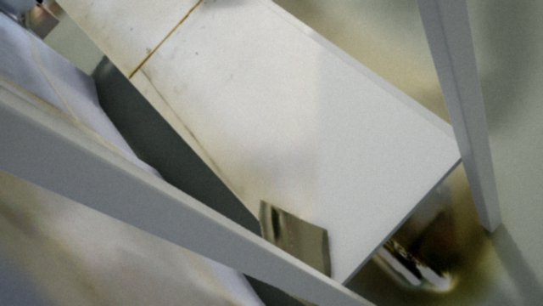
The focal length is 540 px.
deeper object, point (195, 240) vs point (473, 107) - Point (473, 107).
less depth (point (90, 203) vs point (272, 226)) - Point (90, 203).
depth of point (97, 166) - 397 mm.
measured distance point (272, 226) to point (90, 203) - 661 mm.
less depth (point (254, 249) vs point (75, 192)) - Point (75, 192).
